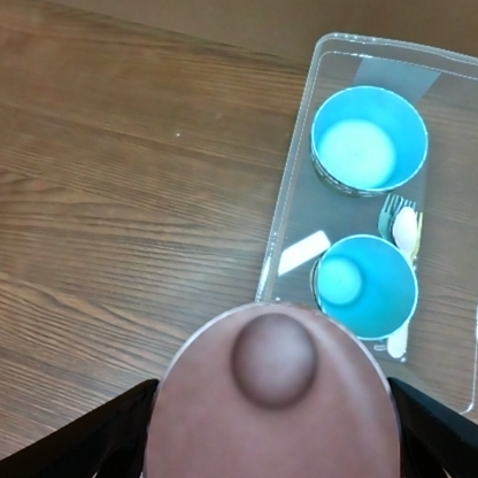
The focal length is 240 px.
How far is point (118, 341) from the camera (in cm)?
26.6
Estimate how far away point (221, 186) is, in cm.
30.5
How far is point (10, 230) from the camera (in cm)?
29.3
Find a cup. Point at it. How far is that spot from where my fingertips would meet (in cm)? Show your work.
Where the fingertips would meet: pixel (273, 397), depth ≈ 8.0 cm
Cup: pixel (361, 272), depth ≈ 25.7 cm
Ahead = object depth - fingertip depth = 25.7 - 8.0 = 17.7 cm
Right of the fingertips ≈ 9.4 cm
Down from the fingertips ≈ -0.2 cm
Distance = √(ahead² + right² + down²) = √(17.7² + 9.4² + (-0.2)²) = 20.0 cm
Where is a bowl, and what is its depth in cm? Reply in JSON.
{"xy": [390, 143], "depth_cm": 28.9}
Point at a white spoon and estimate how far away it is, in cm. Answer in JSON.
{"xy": [405, 239], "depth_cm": 27.1}
